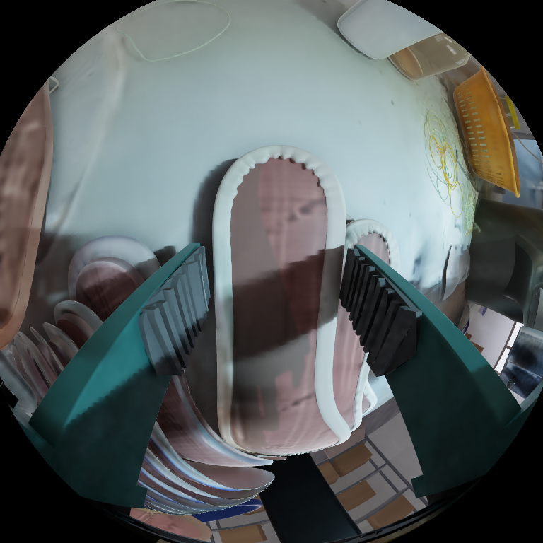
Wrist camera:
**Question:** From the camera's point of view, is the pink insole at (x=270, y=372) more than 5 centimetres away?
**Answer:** Yes.

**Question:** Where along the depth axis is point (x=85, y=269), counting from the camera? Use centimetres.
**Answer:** ~6.8 centimetres.

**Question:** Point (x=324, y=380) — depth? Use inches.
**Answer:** ~3.2 inches.

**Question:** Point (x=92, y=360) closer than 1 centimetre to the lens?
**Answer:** No.

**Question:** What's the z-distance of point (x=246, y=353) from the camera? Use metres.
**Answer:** ~0.082 metres.

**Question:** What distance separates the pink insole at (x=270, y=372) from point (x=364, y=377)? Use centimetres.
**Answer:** ~7.6 centimetres.

